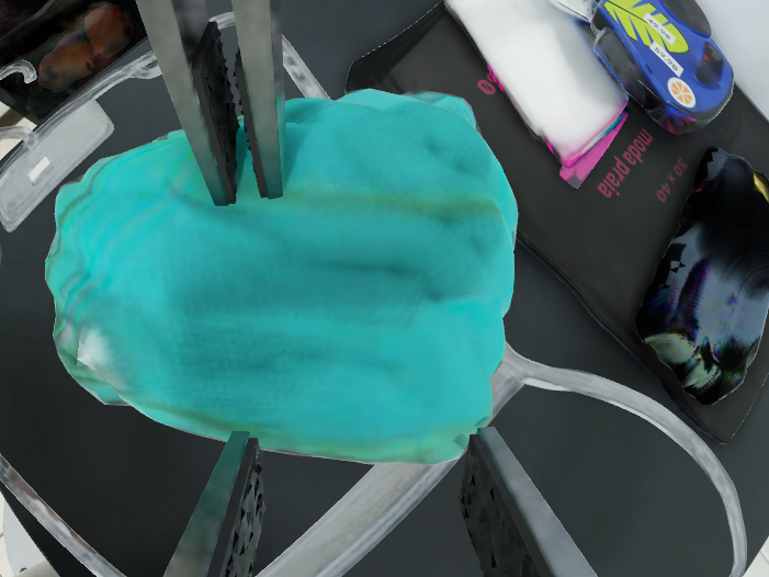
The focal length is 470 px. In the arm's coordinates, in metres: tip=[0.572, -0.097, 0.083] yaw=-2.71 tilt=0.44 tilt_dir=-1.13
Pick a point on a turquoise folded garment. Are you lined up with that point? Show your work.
Turquoise folded garment: at (404, 212)
Going straight down, the gripper lands at: (358, 454)
Error right in the image ≈ 0.012 m
Error up in the image ≈ 0.069 m
Image right, in the arm's axes = (cos(yaw), sin(yaw)) = (cos(-2.71), sin(-2.71)) = (-0.908, -0.418)
Image up, in the arm's axes = (-sin(yaw), cos(yaw)) = (0.418, -0.908)
Move = error right × image right + error up × image up = 0.012 × (-0.908, -0.418) + 0.069 × (0.418, -0.908) = (0.018, -0.068) m
Target = tip + move = (0.572, -0.097) + (0.018, -0.068) = (0.590, -0.165) m
Length of the move = √(0.018² + (-0.068)²) = 0.070 m
Lined up (within 0.02 m)? 0.070 ≥ 0.02, so no
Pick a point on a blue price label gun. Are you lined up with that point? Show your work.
Blue price label gun: at (690, 94)
Going straight down, the gripper lands at: (358, 454)
Error right in the image ≈ 0.267 m
Error up in the image ≈ 0.206 m
Image right, in the arm's axes = (cos(yaw), sin(yaw)) = (cos(-2.71), sin(-2.71)) = (-0.908, -0.418)
Image up, in the arm's axes = (-sin(yaw), cos(yaw)) = (0.418, -0.908)
Move = error right × image right + error up × image up = 0.267 × (-0.908, -0.418) + 0.206 × (0.418, -0.908) = (-0.156, -0.299) m
Target = tip + move = (0.572, -0.097) + (-0.156, -0.299) = (0.416, -0.396) m
Length of the move = √((-0.156)² + (-0.299)²) = 0.337 m
Lined up (within 0.02 m)? 0.337 ≥ 0.02, so no
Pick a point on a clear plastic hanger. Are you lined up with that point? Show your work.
Clear plastic hanger: at (36, 155)
Going straight down, the gripper lands at: (358, 454)
Error right in the image ≈ -0.236 m
Error up in the image ≈ 0.169 m
Image right, in the arm's axes = (cos(yaw), sin(yaw)) = (cos(-2.71), sin(-2.71)) = (-0.908, -0.418)
Image up, in the arm's axes = (-sin(yaw), cos(yaw)) = (0.418, -0.908)
Move = error right × image right + error up × image up = -0.236 × (-0.908, -0.418) + 0.169 × (0.418, -0.908) = (0.285, -0.055) m
Target = tip + move = (0.572, -0.097) + (0.285, -0.055) = (0.857, -0.152) m
Length of the move = √(0.285² + (-0.055)²) = 0.290 m
Lined up (within 0.02 m)? 0.290 ≥ 0.02, so no
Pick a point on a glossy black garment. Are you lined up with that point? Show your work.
Glossy black garment: at (716, 268)
Going straight down, the gripper lands at: (358, 454)
Error right in the image ≈ 0.259 m
Error up in the image ≈ 0.073 m
Image right, in the arm's axes = (cos(yaw), sin(yaw)) = (cos(-2.71), sin(-2.71)) = (-0.908, -0.418)
Image up, in the arm's axes = (-sin(yaw), cos(yaw)) = (0.418, -0.908)
Move = error right × image right + error up × image up = 0.259 × (-0.908, -0.418) + 0.073 × (0.418, -0.908) = (-0.205, -0.175) m
Target = tip + move = (0.572, -0.097) + (-0.205, -0.175) = (0.367, -0.272) m
Length of the move = √((-0.205)² + (-0.175)²) = 0.270 m
Lined up (within 0.02 m)? 0.270 ≥ 0.02, so no
